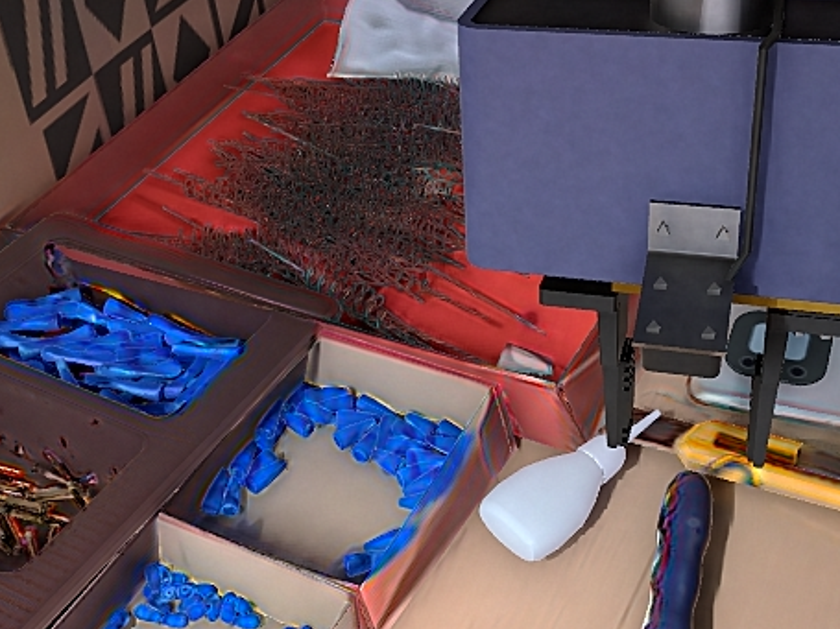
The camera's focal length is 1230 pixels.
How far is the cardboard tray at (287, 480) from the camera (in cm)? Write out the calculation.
True size ≈ 10.6 cm
Edge pixels: (281, 562), (422, 361)
Size in the image = √((422 − 281)² + (562 − 361)²) = 246 px
Depth = focal length × true size ÷ size in the image = 1230 × 10.6 ÷ 246 = 53.0 cm
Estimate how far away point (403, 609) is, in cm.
48.8
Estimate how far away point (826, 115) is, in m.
0.35
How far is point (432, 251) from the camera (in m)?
0.66
